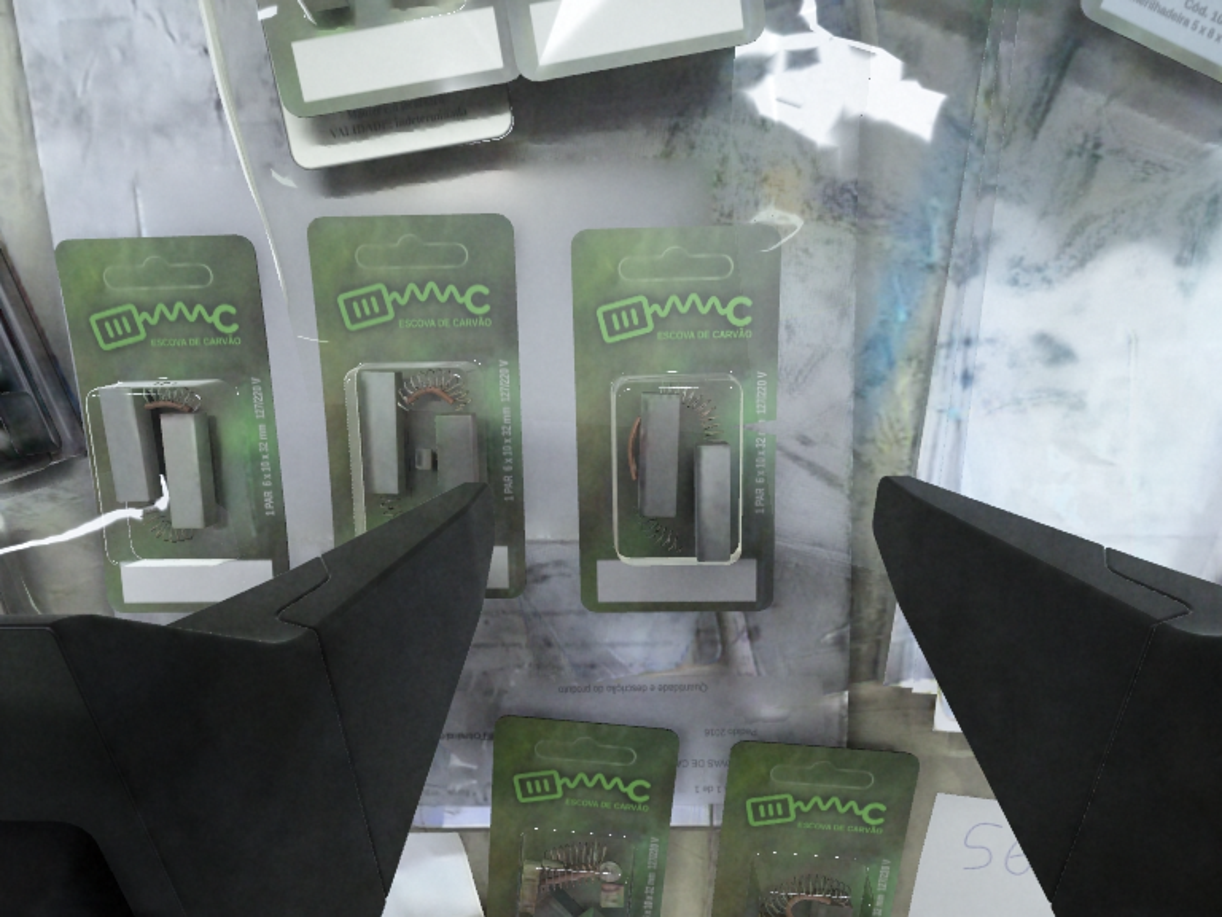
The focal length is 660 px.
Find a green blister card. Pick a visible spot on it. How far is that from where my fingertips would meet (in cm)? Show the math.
Where the fingertips would meet: at (682, 510), depth ≈ 11.0 cm
Green blister card: at (180, 449), depth ≈ 17.3 cm
Ahead = object depth - fingertip depth = 17.3 - 11.0 = 6.3 cm
Right of the fingertips ≈ -12.5 cm
Down from the fingertips ≈ -1.1 cm
Distance = sqrt(ahead^2 + right^2 + down^2) = sqrt(6.3^2 + (-12.5)^2 + (-1.1)^2) = 14.0 cm
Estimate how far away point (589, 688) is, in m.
0.194
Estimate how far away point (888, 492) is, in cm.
10.2
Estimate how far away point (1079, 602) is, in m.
0.064
